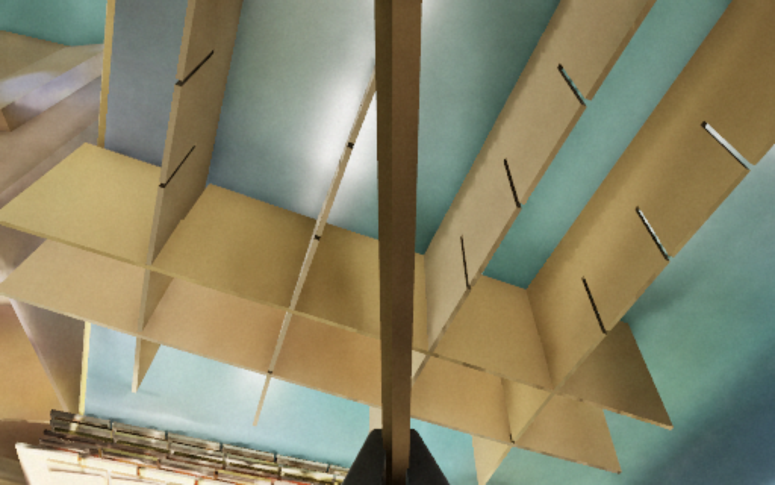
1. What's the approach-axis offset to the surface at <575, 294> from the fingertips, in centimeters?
Close to 21.4 centimeters.
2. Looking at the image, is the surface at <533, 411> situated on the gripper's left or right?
right
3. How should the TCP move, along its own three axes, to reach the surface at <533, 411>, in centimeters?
Using the gripper's own axes, the move from the fingertips to the surface at <533, 411> is 9.4 centimeters right, 14.4 centimeters down and 19.1 centimeters forward.
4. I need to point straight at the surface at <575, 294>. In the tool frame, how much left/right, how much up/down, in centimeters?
To center the surface at <575, 294> on the tool axis, the gripper moves 12.0 centimeters right and 7.1 centimeters down.
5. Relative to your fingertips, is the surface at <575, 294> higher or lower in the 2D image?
In the 2D image, the surface at <575, 294> appears higher than the fingertips.
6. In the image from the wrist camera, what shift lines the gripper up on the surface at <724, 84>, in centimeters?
Move 17.2 centimeters right and 6.2 centimeters up to align with the surface at <724, 84>.
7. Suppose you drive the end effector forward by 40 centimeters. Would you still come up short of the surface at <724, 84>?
No.
